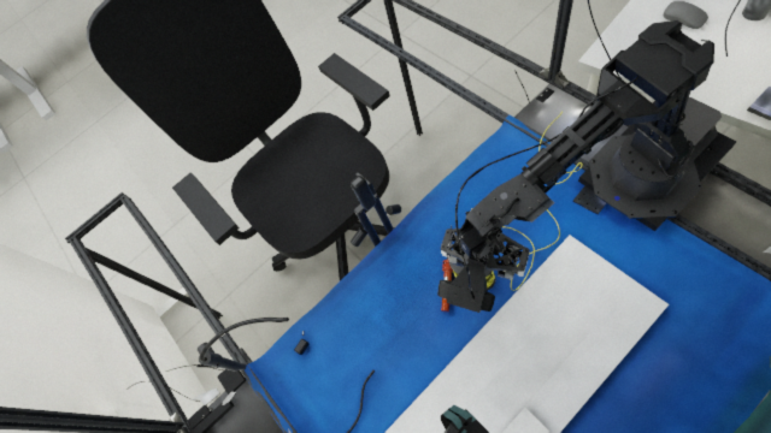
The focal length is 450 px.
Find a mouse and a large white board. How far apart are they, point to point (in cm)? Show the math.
Mouse: at (690, 17), depth: about 116.3 cm
Large white board: at (524, 340), depth: about 89.1 cm
Gap across the image: about 91.0 cm
Depth gap = 116.3 - 89.1 = 27.2 cm
Total distance = sqrt(gap across the image^2 + depth gap^2) = sqrt(91.0^2 + 27.2^2) = 95.0 cm
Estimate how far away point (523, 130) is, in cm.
110.3
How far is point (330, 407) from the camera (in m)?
0.929
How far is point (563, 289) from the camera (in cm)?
92.0
